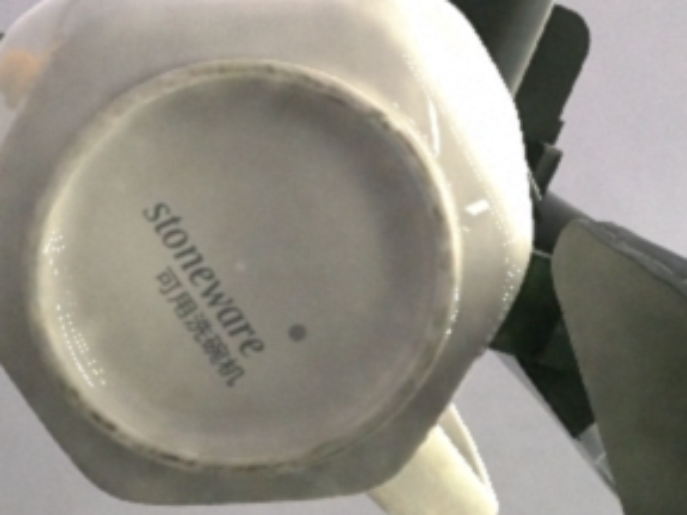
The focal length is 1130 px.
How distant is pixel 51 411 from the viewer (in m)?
0.128

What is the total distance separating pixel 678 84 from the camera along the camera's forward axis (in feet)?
2.748

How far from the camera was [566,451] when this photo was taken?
84.6 centimetres

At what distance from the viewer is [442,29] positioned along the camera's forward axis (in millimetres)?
135

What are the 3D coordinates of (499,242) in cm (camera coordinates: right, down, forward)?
(1.7, -0.2, 12.7)

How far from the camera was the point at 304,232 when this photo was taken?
0.415 feet

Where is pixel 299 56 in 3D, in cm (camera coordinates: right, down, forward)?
(-0.5, -2.1, 11.9)

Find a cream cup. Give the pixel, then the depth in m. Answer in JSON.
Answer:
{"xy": [239, 139], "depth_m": 0.123}

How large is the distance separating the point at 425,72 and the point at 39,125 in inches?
1.66

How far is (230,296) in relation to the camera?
5.04 inches

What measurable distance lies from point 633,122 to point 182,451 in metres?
0.754

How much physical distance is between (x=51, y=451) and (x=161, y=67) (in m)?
0.729

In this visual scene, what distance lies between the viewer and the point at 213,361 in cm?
13.0

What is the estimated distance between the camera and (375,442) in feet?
0.430

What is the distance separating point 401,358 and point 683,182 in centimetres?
75.8
